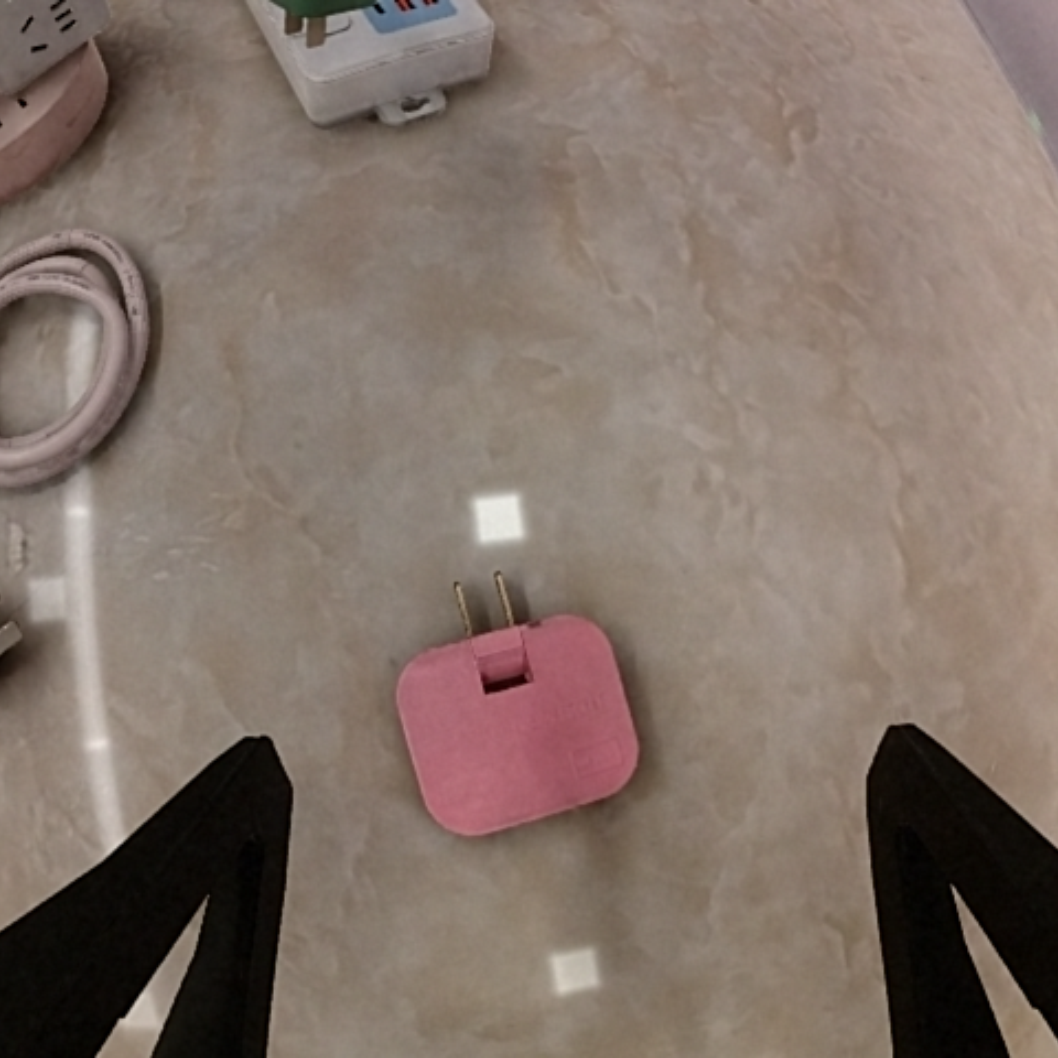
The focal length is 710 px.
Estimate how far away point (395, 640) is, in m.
0.21
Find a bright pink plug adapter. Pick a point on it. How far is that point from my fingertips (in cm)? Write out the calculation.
Where the fingertips would meet: pixel (574, 779), depth ≈ 10.0 cm
Bright pink plug adapter: pixel (560, 741), depth ≈ 20.0 cm
Forward = object depth - fingertip depth = 20.0 - 10.0 = 10.0 cm
Right of the fingertips ≈ 0.1 cm
Down from the fingertips ≈ 2.5 cm
Total distance = √(forward² + right² + down²) = √(10.0² + 0.1² + 2.5²) = 10.3 cm
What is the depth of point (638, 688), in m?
0.22
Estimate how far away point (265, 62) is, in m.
0.24
